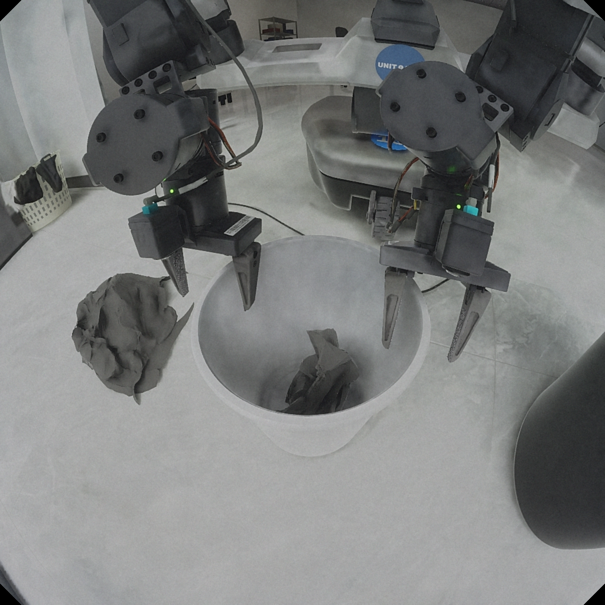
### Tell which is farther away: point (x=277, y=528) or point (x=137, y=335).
point (x=137, y=335)

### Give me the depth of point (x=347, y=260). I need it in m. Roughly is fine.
0.34 metres

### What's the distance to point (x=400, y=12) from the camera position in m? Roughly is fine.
0.27 metres

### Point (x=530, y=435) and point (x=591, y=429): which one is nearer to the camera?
point (x=591, y=429)

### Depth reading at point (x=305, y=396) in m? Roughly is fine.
0.30 metres

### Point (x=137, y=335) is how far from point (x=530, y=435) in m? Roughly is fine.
0.73 metres

